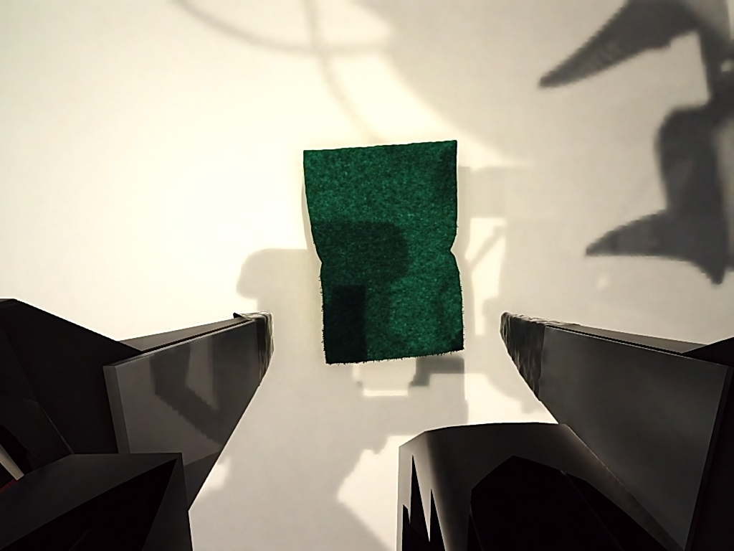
So is the point at (270, 301) further from the camera than 6cm, would you say?
=> Yes
Is it the point at (343, 378) or the point at (537, 536) that's closer to the camera?
=> The point at (537, 536)
Looking at this photo, is the point at (36, 419) or the point at (289, 447) farther from where the picture was taken?
=> The point at (289, 447)
Work out how far the point at (499, 49) is from the camera's viewpoint. Round it.
=> About 15cm
I'd like the distance from the camera to the point at (605, 289). Round it.
=> About 17cm
Using depth, how far is the point at (605, 289) from the point at (270, 301)? Round it.
=> About 20cm
